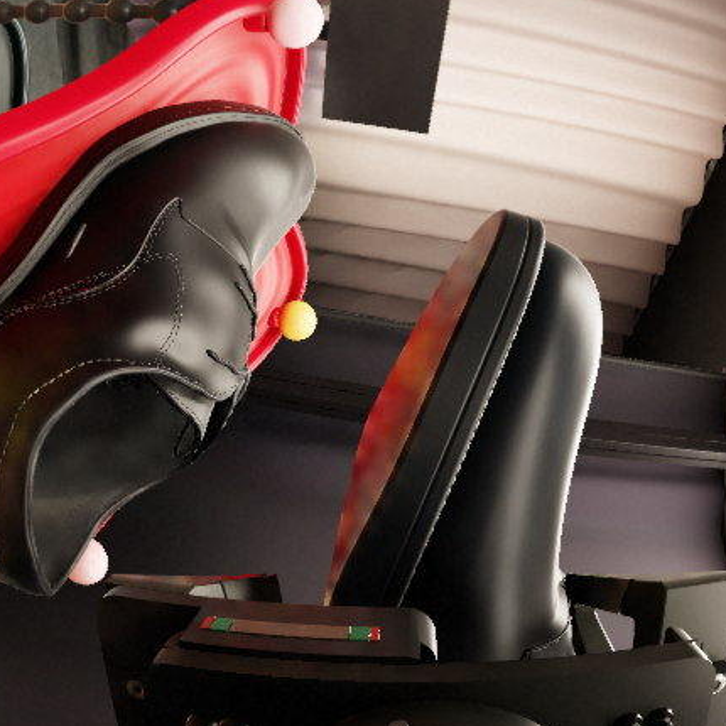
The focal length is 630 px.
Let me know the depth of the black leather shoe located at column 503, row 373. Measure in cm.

~14 centimetres

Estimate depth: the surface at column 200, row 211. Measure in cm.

~25 centimetres

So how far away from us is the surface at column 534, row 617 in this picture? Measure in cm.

~15 centimetres

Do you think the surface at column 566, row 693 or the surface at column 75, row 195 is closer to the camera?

The surface at column 566, row 693

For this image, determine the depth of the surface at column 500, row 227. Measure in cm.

~14 centimetres

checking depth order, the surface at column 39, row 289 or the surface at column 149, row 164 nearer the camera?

The surface at column 39, row 289

